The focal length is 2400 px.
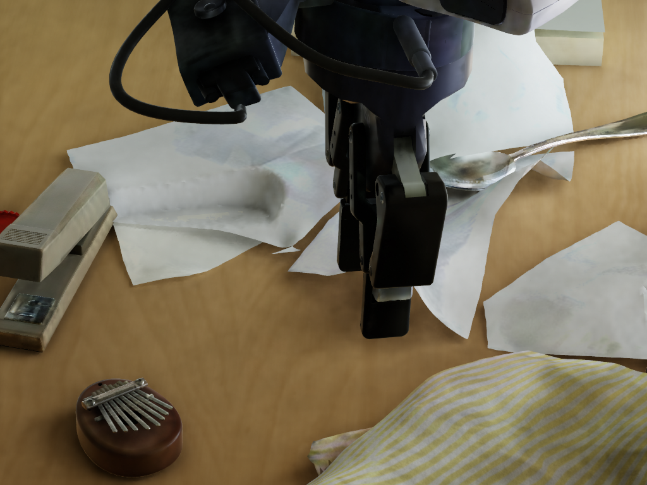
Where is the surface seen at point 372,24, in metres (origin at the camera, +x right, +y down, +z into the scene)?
(0.021, -0.091, 1.003)

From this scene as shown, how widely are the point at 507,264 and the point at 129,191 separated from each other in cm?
24.2

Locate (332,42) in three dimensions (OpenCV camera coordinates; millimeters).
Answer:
(4, -85, 1017)

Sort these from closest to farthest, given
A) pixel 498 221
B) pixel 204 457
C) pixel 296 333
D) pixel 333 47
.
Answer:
1. pixel 333 47
2. pixel 204 457
3. pixel 296 333
4. pixel 498 221

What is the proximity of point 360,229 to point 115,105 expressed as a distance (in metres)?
0.567

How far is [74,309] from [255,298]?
0.108m

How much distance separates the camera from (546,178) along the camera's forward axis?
154.4 centimetres

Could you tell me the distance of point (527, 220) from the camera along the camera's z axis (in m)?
1.505

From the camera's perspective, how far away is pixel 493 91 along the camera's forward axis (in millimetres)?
1572

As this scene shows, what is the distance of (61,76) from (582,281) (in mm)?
421

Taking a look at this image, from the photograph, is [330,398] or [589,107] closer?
[330,398]

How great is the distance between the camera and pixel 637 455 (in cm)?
125.6

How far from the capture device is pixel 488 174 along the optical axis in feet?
5.050

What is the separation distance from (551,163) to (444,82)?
1.722 ft

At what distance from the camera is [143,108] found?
0.927 metres

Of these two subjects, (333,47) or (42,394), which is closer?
(333,47)

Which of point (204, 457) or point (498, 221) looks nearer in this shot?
point (204, 457)

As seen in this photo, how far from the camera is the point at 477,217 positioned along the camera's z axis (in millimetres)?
1451

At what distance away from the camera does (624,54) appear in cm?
167.0

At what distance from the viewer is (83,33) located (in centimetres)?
168.8

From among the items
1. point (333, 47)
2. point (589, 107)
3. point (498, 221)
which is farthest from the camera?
point (589, 107)

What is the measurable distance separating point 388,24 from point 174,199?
1.727 feet

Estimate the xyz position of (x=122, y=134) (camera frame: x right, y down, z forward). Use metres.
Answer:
(-0.133, -0.072, 1.582)
